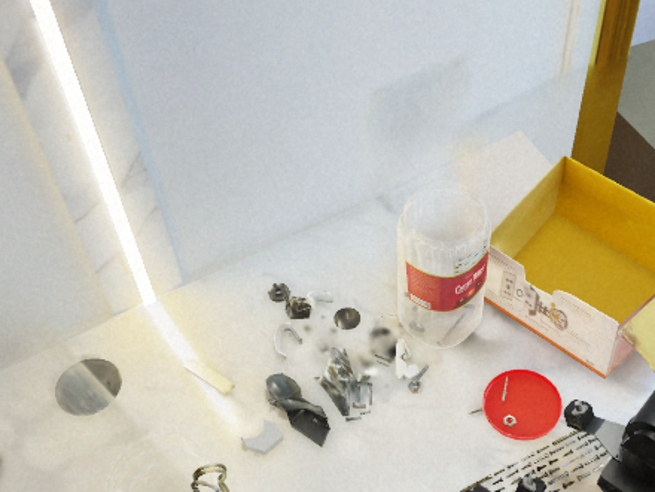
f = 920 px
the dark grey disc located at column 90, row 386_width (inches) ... 3.4
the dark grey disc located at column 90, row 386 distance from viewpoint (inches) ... 48.6
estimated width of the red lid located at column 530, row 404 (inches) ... 4.1
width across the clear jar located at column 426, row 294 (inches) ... 4.6
